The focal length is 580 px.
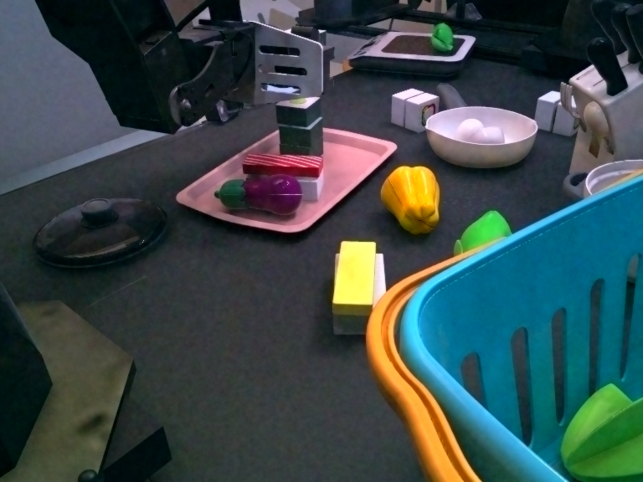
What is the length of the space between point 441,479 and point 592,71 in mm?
464

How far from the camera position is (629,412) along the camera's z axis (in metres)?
0.284

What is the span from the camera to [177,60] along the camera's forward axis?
1.238 feet

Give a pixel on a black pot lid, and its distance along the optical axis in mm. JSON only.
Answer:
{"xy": [77, 239], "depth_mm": 498}

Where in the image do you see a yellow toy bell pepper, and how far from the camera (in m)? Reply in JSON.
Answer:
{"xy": [411, 226], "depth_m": 0.497}

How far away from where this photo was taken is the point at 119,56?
1.153 feet

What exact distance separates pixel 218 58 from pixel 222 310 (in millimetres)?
181

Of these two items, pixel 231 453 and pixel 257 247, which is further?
pixel 257 247

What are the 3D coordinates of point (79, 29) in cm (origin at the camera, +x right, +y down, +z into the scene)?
(-14.5, -12.7, 34.9)

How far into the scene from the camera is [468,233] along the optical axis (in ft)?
1.427

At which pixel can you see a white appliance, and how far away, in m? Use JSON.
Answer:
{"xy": [394, 55], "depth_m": 0.874}

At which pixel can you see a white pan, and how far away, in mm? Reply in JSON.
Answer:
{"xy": [524, 127], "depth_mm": 648}

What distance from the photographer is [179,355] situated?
393mm

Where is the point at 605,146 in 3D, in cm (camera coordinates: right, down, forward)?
(24.8, -8.2, 50.8)

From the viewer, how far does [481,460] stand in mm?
180

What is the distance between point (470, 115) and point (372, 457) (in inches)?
18.61

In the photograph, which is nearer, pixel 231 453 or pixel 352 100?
pixel 231 453

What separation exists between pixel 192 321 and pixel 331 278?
11.3 centimetres

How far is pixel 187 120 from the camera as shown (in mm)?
390

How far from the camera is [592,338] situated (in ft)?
1.288

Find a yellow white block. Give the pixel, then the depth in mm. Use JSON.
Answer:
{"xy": [357, 262], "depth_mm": 420}

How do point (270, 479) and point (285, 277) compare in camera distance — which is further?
point (285, 277)
